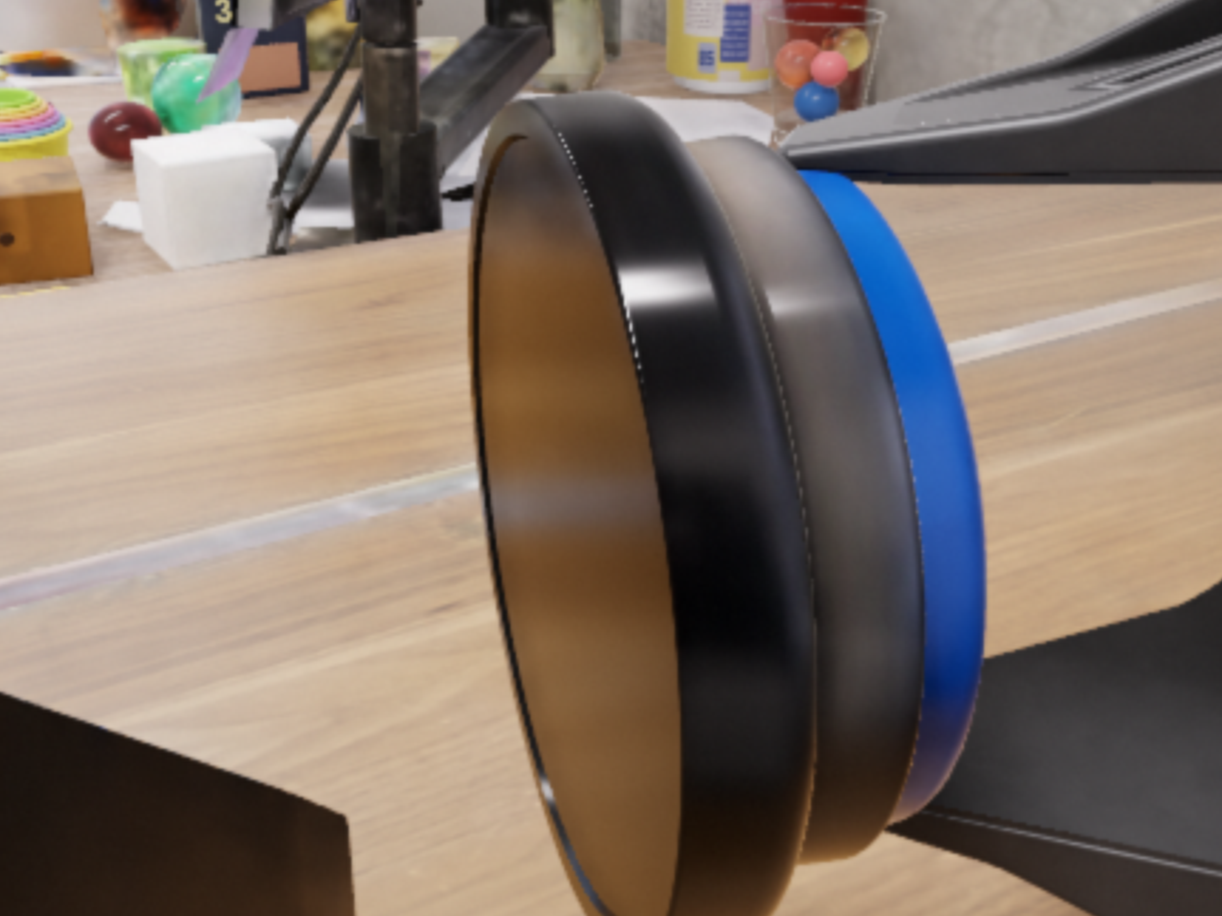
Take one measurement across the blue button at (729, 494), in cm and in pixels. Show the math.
Real size ≈ 6.5 cm
Endpoints: (679, 136), (786, 890)
Apparent size = √((786 - 679)² + (890 - 136)²) = 762 px
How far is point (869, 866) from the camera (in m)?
0.31
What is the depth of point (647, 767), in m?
0.13
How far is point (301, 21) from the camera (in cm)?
129.9
